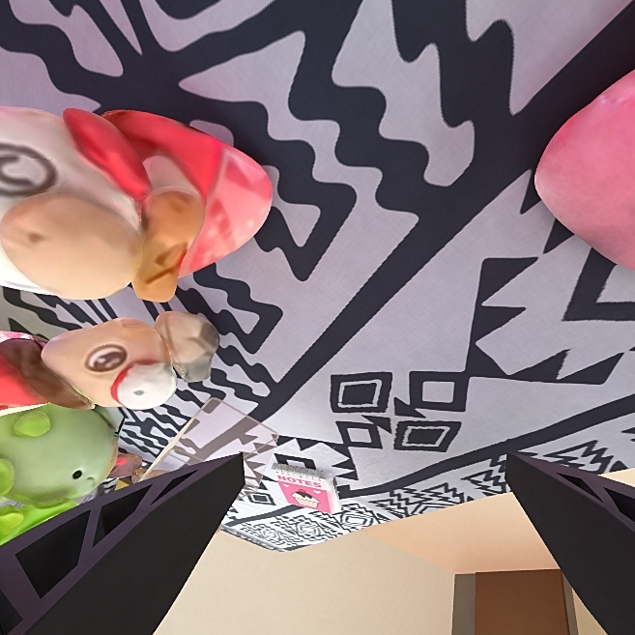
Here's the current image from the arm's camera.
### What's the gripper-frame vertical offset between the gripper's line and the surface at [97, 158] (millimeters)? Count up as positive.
+105

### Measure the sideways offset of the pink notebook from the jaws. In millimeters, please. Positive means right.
-96

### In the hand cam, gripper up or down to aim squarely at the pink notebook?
down

